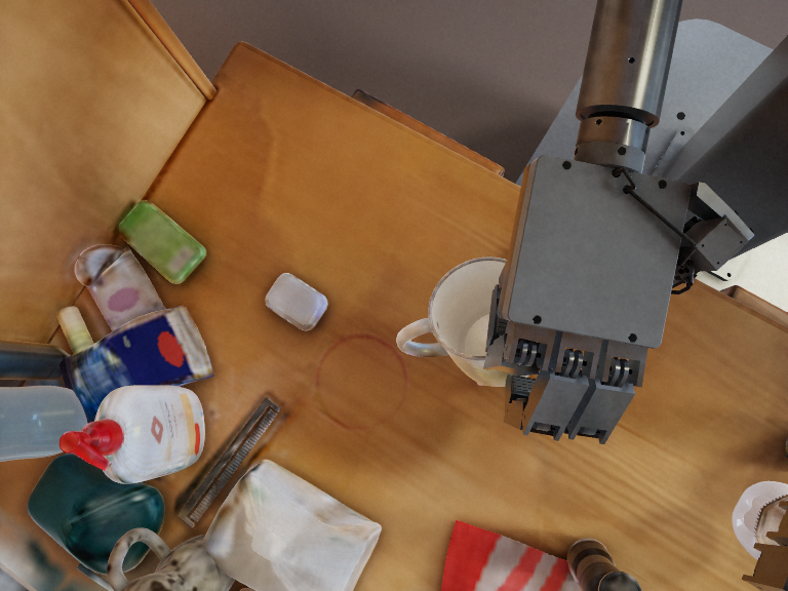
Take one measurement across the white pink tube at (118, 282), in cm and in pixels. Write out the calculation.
Actual span ≈ 5.6 cm
Edge pixels: (94, 299), (142, 267)
Span in the image = √((142 - 94)² + (299 - 267)²) = 58 px
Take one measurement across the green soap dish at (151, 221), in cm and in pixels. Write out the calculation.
Actual span ≈ 4.8 cm
Edge pixels: (145, 259), (177, 223)
Span in the image = √((177 - 145)² + (259 - 223)²) = 48 px
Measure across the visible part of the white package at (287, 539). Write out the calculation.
Actual span ≈ 14.0 cm
Edge pixels: (223, 502), (357, 580)
Span in the image = √((357 - 223)² + (580 - 502)²) = 155 px
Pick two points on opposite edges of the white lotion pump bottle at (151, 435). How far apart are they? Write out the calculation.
Actual span ≈ 8.0 cm
Edge pixels: (143, 385), (159, 476)
Span in the image = √((159 - 143)² + (476 - 385)²) = 92 px
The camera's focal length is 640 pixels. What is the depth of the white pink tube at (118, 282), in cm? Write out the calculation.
Distance = focal length · actual span / span in the image = 640 · 5.6 / 58 = 61.8 cm
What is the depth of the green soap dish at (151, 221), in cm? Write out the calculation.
Distance = focal length · actual span / span in the image = 640 · 4.8 / 48 = 64.0 cm
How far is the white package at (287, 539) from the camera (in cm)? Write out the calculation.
Distance = focal length · actual span / span in the image = 640 · 14.0 / 155 = 57.8 cm
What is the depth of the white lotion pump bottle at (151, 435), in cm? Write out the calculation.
Distance = focal length · actual span / span in the image = 640 · 8.0 / 92 = 55.7 cm
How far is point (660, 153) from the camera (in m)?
0.976
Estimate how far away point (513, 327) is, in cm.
38.6
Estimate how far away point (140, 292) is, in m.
0.642
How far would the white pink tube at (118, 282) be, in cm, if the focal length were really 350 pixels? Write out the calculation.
Distance = focal length · actual span / span in the image = 350 · 5.6 / 58 = 33.8 cm
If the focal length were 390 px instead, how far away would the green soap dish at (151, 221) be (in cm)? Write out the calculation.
Distance = focal length · actual span / span in the image = 390 · 4.8 / 48 = 39.0 cm
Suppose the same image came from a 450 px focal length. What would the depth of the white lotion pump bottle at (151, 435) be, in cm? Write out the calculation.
Distance = focal length · actual span / span in the image = 450 · 8.0 / 92 = 39.1 cm
